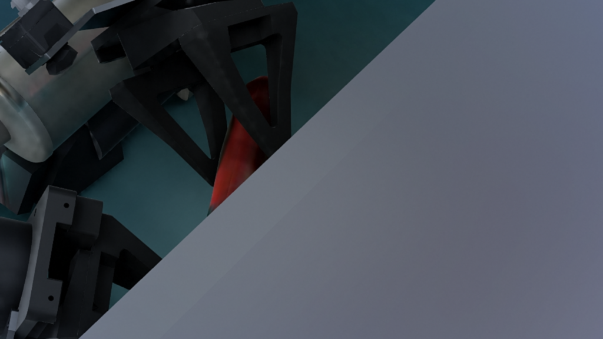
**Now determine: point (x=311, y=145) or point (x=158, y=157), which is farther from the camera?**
point (x=158, y=157)

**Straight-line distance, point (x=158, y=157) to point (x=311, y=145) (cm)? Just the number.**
47.8

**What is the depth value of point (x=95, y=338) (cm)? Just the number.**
42.1

